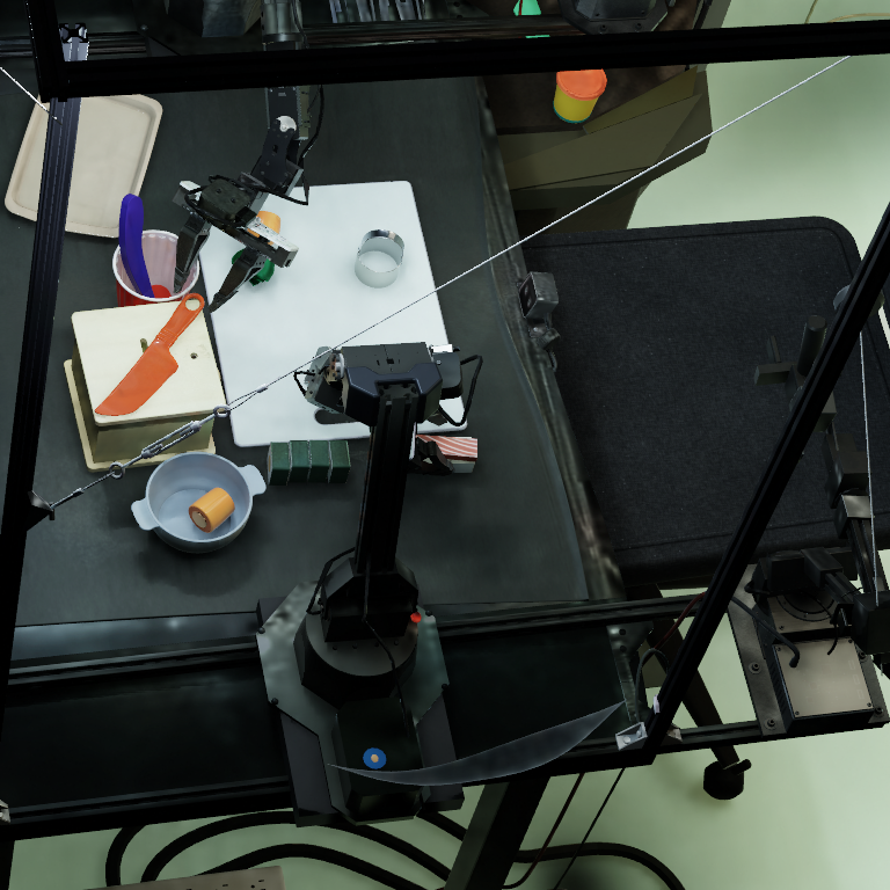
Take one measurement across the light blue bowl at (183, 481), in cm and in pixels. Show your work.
Actual span ≈ 12.1 cm
Edges: (153, 471), (244, 524)
Span in pixels = √((244 − 153)² + (524 − 471)²) = 105 px
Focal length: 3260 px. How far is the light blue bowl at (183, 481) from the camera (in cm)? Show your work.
Distance = focal length × actual span ÷ span in pixels = 3260 × 12.1 ÷ 105 = 375.7 cm
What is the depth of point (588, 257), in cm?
420.4
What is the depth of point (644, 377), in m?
4.118
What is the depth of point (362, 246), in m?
3.934
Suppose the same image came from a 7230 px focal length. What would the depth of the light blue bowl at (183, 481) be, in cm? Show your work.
Distance = focal length × actual span ÷ span in pixels = 7230 × 12.1 ÷ 105 = 833.2 cm
